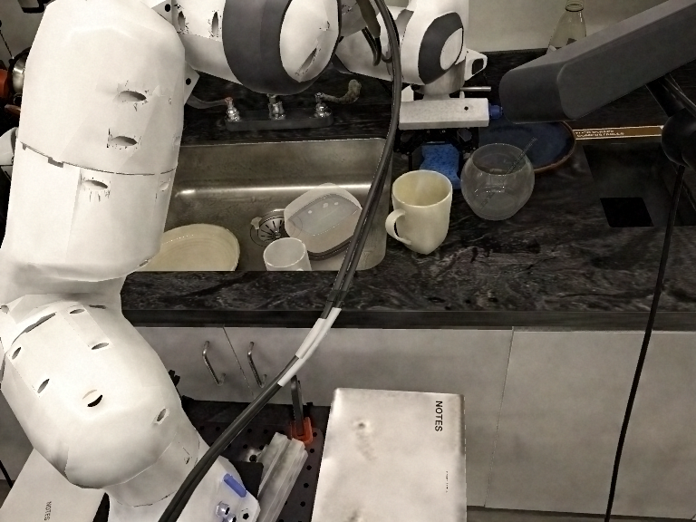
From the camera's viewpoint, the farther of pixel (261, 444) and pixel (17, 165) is pixel (261, 444).
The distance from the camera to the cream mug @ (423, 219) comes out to 84 cm.
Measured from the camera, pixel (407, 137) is 115 cm away.
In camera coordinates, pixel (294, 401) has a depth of 83 cm.
